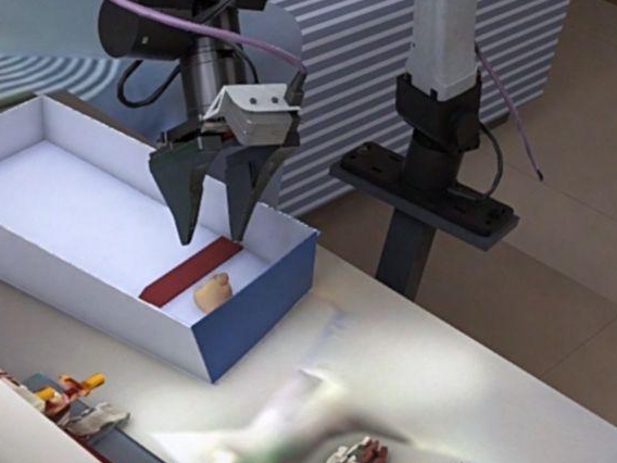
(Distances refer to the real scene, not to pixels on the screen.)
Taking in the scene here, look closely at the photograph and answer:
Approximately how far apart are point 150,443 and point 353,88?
1.166 m

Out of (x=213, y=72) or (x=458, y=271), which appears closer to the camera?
(x=213, y=72)

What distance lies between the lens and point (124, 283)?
1171 mm

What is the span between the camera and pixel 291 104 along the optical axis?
38.85 inches

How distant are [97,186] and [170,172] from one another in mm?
276

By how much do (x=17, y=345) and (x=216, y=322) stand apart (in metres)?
0.183

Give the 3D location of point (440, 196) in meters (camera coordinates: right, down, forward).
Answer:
(0.147, -0.039, 1.391)

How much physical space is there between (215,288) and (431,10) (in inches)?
14.17

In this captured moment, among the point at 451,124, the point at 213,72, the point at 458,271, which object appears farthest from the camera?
the point at 458,271

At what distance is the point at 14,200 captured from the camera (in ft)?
4.115

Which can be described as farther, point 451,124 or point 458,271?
point 458,271

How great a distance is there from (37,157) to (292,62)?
47.4 centimetres

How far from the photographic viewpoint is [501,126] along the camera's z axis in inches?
107.49

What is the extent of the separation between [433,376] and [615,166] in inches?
64.25

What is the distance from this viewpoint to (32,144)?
1.349m

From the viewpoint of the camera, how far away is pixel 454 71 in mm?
1288

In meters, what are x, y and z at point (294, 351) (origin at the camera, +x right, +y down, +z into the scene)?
(-0.013, 0.113, 1.138)

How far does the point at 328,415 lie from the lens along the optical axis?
107.1 cm

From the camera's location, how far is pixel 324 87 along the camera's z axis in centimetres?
199.1

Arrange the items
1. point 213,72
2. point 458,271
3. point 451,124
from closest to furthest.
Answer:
1. point 213,72
2. point 451,124
3. point 458,271

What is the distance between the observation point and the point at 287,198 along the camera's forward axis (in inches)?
80.69

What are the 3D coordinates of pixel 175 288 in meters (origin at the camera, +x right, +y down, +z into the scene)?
(-0.129, 0.055, 1.171)
